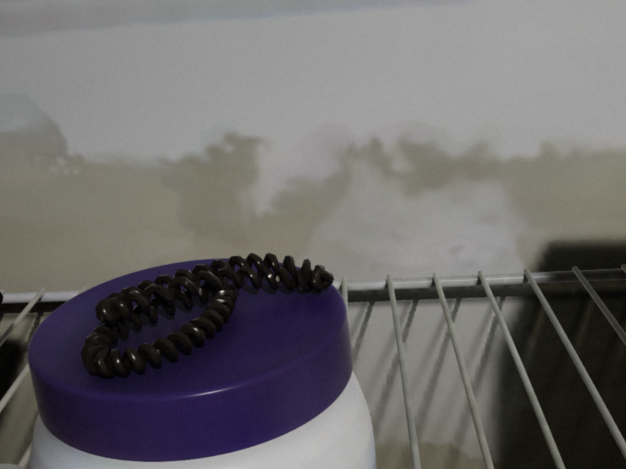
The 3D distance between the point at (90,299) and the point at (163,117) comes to 236 millimeters.
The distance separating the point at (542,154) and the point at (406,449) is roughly 209 millimeters.
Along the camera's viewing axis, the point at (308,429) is 212 millimeters out.
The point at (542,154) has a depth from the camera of 472 millimeters.
